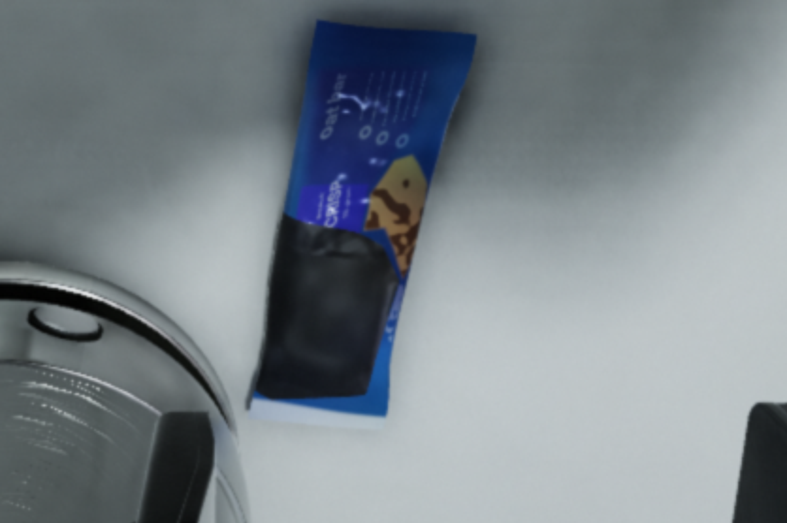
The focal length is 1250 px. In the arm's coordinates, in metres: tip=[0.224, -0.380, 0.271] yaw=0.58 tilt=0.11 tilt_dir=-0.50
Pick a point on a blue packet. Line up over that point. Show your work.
Blue packet: pixel (354, 213)
Going straight down, the gripper lands at: (297, 49)
Error right in the picture ≈ 0.018 m
Error up in the picture ≈ -0.050 m
Picture right, in the arm's axes = (cos(yaw), sin(yaw)) = (cos(0.58), sin(0.58)) = (0.836, 0.548)
Picture up, in the arm's axes = (-sin(yaw), cos(yaw)) = (-0.548, 0.836)
Move = error right × picture right + error up × picture up = 0.018 × (0.836, 0.548) + (-0.050) × (-0.548, 0.836) = (0.042, -0.032) m
Target = tip + move = (0.224, -0.380) + (0.042, -0.032) = (0.266, -0.412) m
Length of the move = √(0.042² + (-0.032)²) = 0.053 m
Lined up before moving (within 0.02 m)? 0.053 ≥ 0.02, so no
